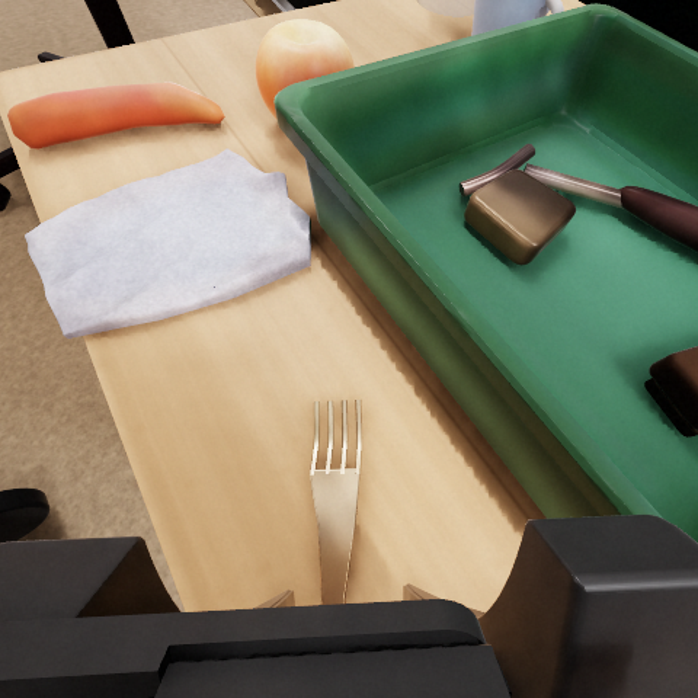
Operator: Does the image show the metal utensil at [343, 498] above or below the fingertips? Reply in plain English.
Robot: In the image, the metal utensil at [343, 498] is above the fingertips.
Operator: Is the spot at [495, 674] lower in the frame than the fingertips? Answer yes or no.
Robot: Yes.
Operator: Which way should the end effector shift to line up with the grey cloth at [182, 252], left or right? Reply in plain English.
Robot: Relative to the gripper, the grey cloth at [182, 252] is on the left.
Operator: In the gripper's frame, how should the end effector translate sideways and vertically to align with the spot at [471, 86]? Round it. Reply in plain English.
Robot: The in-plane displacement from the gripper axis to the spot at [471, 86] amounts to 3 inches right and 9 inches up.
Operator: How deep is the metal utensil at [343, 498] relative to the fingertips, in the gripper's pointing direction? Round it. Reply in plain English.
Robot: The remaining forward travel before the fingers are even with the metal utensil at [343, 498] is 1 inch.
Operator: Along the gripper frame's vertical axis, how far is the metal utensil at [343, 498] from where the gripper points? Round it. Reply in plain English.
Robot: The up/down offset of the metal utensil at [343, 498] from the tool axis, in the end effector's frame, is 1 inch up.
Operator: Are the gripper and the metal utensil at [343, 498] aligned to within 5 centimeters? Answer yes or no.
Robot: yes
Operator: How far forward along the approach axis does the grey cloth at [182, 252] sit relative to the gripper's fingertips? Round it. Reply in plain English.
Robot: The approach-axis offset between the TCP and the grey cloth at [182, 252] is 5 inches.
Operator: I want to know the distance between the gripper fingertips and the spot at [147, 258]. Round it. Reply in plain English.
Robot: The gap between the jaw tips and the spot at [147, 258] is about 8 inches.
